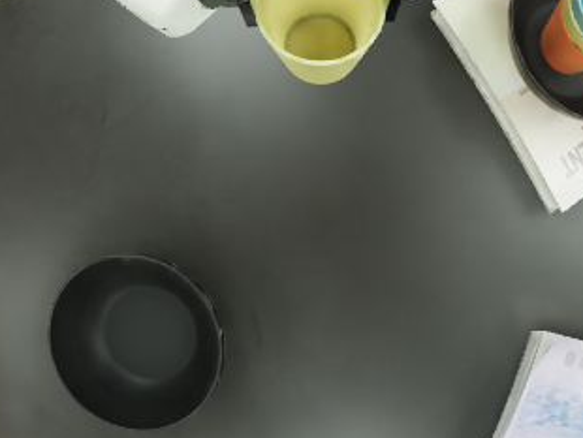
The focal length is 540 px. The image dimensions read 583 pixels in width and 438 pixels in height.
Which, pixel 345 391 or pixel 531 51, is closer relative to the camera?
pixel 531 51

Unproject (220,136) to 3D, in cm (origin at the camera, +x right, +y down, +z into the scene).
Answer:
(-7.3, -8.5, 54.5)

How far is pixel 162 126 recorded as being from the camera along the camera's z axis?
54.8 centimetres

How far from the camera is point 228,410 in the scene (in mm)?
541

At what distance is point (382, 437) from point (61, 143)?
1.552 feet

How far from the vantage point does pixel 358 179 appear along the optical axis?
537 millimetres

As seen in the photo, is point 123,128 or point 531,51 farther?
point 123,128

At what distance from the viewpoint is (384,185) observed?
53.6 centimetres

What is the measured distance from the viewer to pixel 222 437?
541 millimetres

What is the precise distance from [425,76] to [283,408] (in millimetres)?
374

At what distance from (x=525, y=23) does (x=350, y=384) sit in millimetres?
402

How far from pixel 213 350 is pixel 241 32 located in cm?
32.9

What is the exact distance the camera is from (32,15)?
558 mm

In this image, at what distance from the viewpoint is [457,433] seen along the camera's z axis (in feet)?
1.734

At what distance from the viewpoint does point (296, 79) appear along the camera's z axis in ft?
1.776

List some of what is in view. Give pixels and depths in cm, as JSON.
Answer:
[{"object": "black bowl", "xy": [141, 348], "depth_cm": 52.8}]

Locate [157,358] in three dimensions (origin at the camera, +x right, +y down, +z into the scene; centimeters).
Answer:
(-13.3, 14.6, 52.7)

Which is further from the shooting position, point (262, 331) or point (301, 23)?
point (262, 331)
